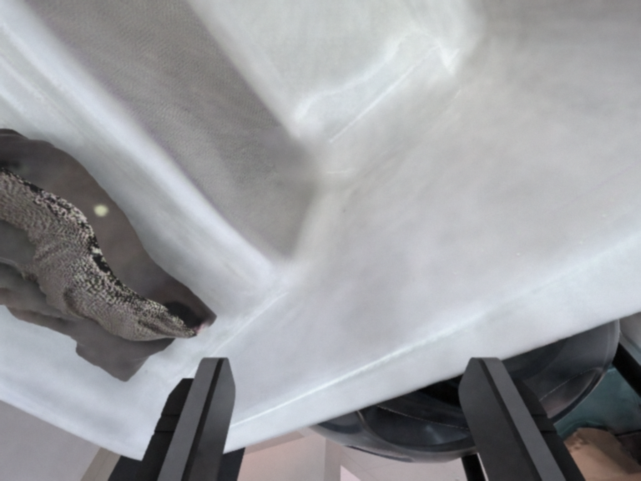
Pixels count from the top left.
How far forward is the grey cloth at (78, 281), measured from the fingertips along where the gripper points? I need it in m.
0.081 m

Would a 0.06 m advance of the TCP along its approach vector fall short of the spot at (461, 330)? Reply YES or NO.
NO

The grey cloth: left or right of the hand?
left

How far am I from the spot at (20, 109), measured at the fingertips? I need it in m.
0.249 m

hmm, the spot at (461, 330)... left of my hand or right?
right

How far in front of the tool tip does the spot at (344, 186) sit along the gripper's axis, ignoring sideways offset? I need it in m.
0.279 m

